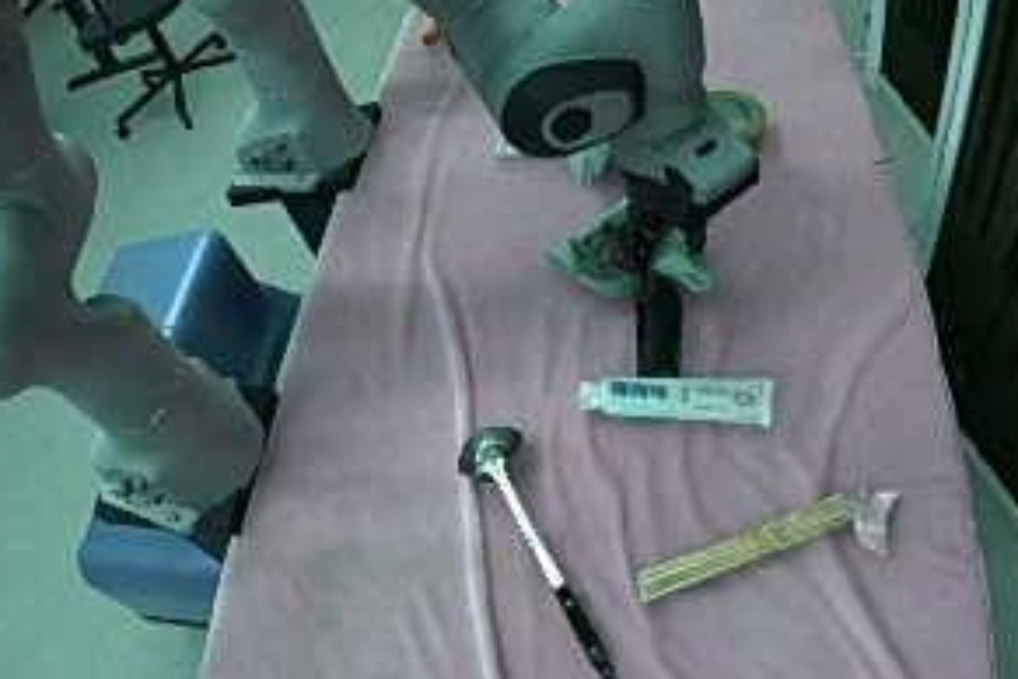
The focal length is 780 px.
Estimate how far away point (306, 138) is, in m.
0.96
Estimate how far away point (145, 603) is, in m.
1.24
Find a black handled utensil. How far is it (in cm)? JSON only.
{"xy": [488, 456], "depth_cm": 70.0}
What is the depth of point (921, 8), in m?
1.62
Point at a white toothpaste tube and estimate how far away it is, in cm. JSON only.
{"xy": [743, 397], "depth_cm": 72.6}
